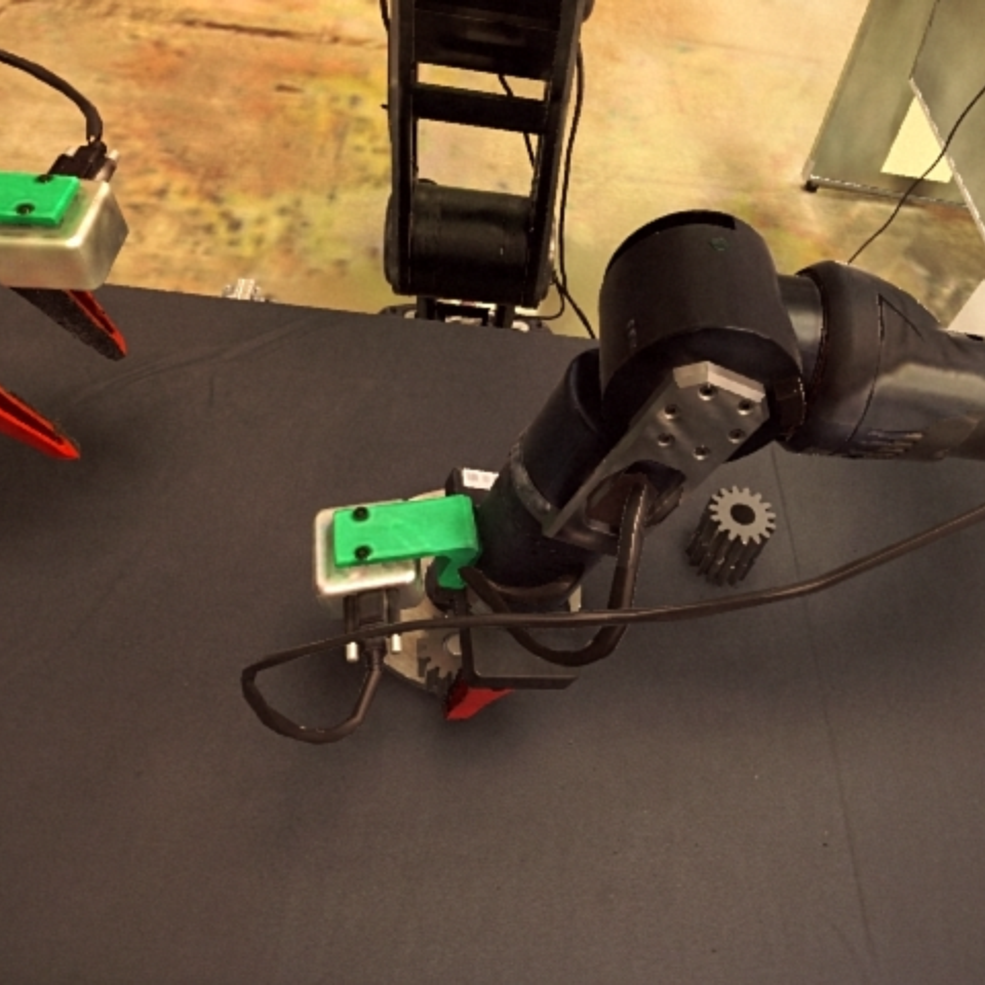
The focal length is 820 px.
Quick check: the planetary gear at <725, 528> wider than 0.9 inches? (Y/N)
Y
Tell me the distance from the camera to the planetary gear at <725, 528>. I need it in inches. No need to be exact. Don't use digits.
Nineteen inches
